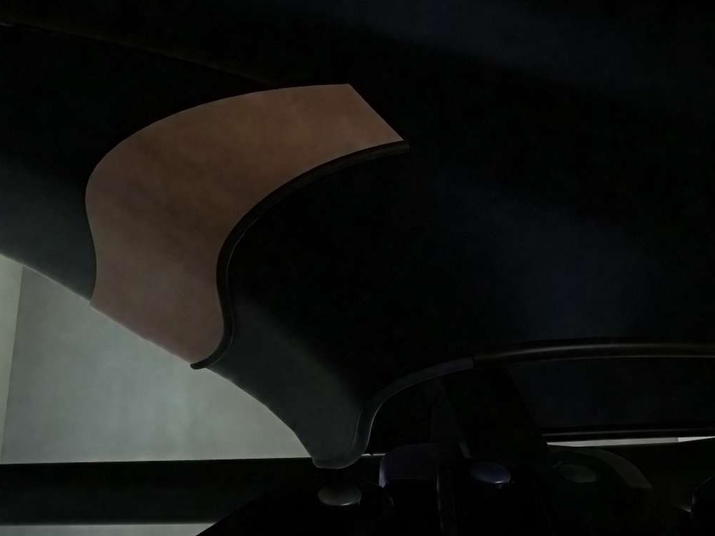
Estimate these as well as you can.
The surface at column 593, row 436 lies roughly 34 millimeters from the fingertips.
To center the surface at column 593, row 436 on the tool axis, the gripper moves 28 millimeters to the right and 11 millimeters down.
